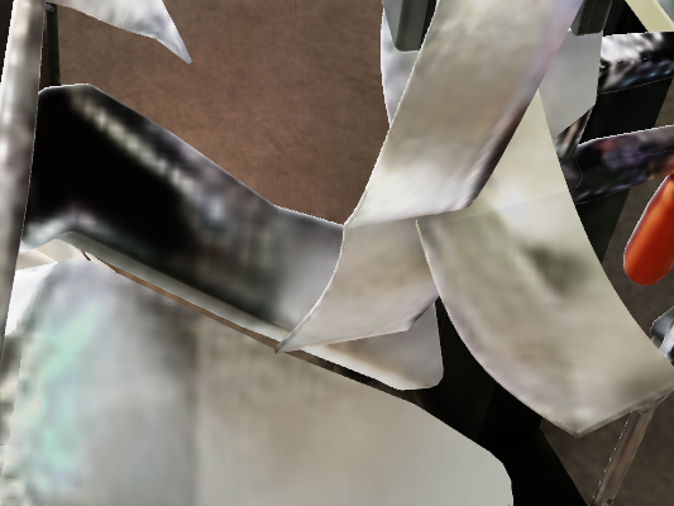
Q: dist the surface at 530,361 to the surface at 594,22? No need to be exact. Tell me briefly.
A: Straight line: 7 cm.
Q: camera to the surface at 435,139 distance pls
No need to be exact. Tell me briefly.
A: Roughly 41 cm.
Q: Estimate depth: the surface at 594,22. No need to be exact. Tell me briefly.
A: I'd estimate 41 cm.
